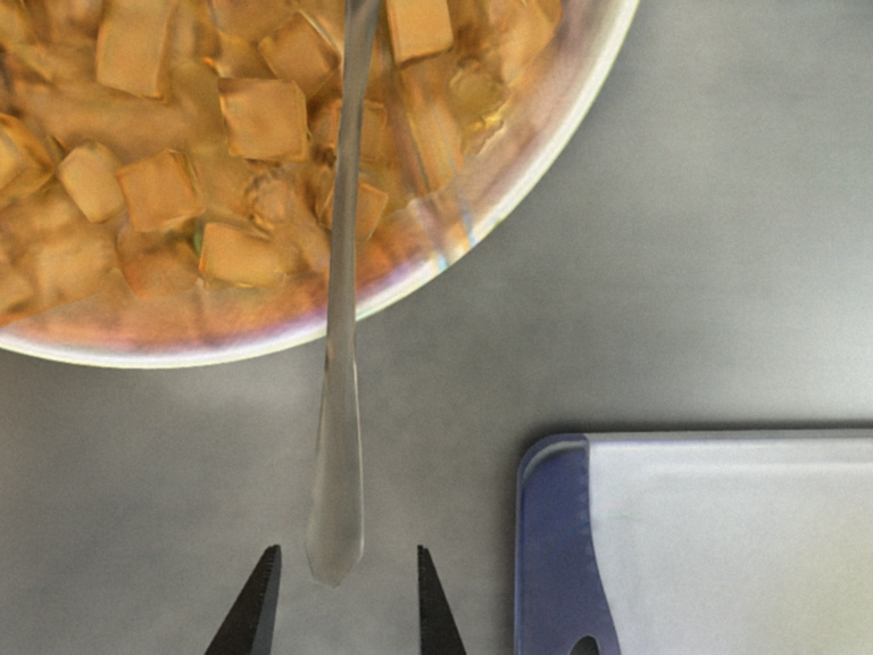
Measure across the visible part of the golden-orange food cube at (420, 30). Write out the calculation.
Actual size ≈ 1.6 cm
Edges: (391, 35), (451, 25)
Apparent size = sqrt((451 - 391)^2 + (35 - 25)^2) = 61 px
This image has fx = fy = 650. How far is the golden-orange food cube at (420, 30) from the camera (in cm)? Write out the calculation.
Depth = focal length * actual size / apparent size = 650 * 1.6 / 61 = 17.0 cm
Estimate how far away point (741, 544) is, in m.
0.214
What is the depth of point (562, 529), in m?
0.213
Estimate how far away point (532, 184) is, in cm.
16.2
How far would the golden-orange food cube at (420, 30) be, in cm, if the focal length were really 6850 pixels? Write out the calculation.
Depth = focal length * actual size / apparent size = 6850 * 1.6 / 61 = 179.7 cm
